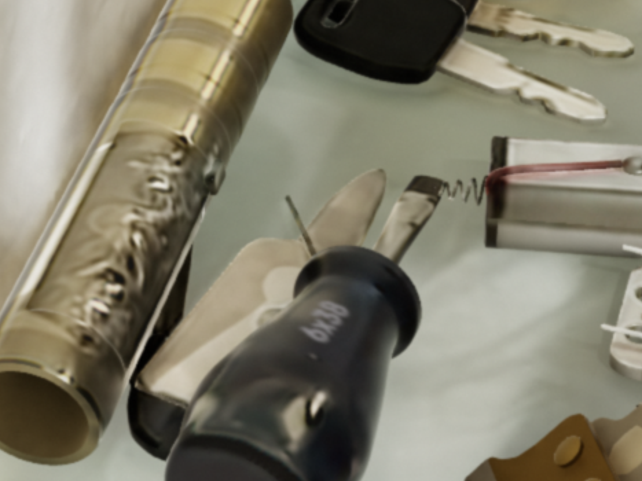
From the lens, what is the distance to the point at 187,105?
1.273ft

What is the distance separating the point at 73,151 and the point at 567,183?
84 millimetres

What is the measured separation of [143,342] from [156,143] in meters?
0.04

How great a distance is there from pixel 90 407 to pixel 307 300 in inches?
1.47

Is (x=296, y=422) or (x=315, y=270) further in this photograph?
(x=315, y=270)

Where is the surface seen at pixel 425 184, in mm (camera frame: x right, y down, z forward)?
(18, -10, 400)

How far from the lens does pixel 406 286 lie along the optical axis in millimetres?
365

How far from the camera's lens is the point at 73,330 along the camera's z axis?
0.35m

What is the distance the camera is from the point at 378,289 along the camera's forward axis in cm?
36.3

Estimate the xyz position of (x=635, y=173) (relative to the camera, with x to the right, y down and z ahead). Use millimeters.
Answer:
(54, -11, 390)

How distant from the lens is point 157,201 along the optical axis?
37.3cm

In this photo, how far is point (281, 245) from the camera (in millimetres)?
394

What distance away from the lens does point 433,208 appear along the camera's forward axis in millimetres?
395

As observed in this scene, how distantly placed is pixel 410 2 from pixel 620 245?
3.09 inches

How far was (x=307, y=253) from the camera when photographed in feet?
1.28

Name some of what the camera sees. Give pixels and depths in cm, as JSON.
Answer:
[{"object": "brass engraved cylinder", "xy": [102, 330], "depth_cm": 35.2}]
